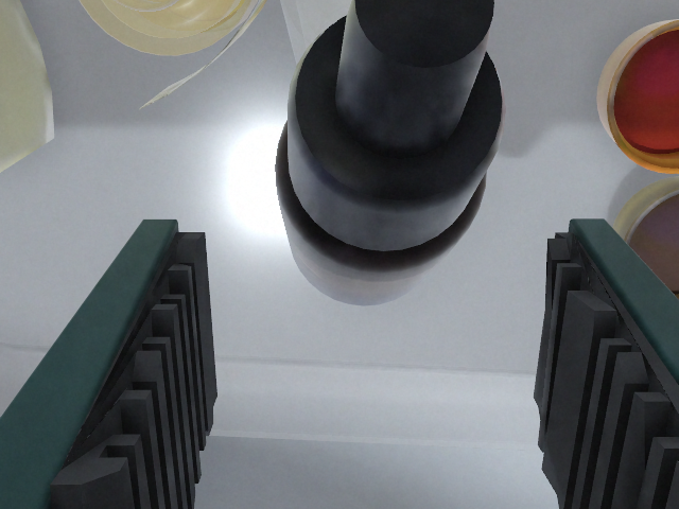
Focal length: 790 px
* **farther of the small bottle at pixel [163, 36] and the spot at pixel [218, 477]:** the spot at pixel [218, 477]
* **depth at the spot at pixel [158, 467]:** 6.5 cm
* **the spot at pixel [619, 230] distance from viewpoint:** 15.0 cm
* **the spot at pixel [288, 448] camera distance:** 17.6 cm
